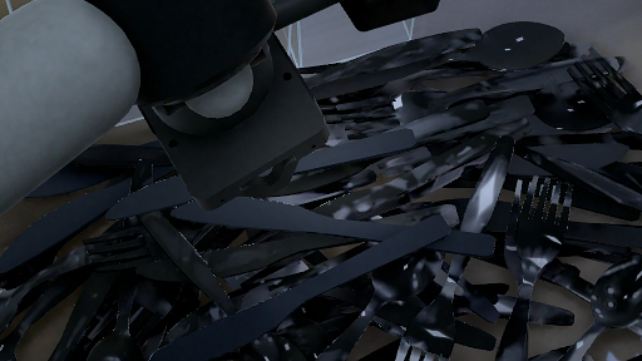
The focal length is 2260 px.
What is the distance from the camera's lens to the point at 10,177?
77.7 centimetres

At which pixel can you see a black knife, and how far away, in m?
(208, 349), 1.152 m

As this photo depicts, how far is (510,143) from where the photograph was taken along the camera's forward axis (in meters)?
1.22

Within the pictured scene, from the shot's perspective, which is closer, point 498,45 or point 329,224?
point 329,224

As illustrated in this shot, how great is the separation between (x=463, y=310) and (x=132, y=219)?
183mm

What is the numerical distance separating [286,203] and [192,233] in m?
0.05

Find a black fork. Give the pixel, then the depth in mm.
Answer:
(630, 120), 1253 mm

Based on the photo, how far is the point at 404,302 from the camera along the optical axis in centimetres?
118.3

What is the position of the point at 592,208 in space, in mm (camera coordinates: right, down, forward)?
(149, 15, 1244)

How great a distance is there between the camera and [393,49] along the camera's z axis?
4.118ft

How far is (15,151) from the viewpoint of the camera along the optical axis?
774mm

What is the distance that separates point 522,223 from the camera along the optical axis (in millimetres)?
1209

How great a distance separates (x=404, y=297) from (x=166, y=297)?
0.413ft

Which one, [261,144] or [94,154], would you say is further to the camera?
[94,154]

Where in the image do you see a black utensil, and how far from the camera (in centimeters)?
[467,339], 117.7 centimeters

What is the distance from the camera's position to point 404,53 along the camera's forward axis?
4.113 ft

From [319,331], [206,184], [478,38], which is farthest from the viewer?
[478,38]

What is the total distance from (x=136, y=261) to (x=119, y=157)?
86mm

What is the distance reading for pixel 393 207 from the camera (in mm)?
1212

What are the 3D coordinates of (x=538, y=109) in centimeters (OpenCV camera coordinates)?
(12.1, -3.9, 125.7)
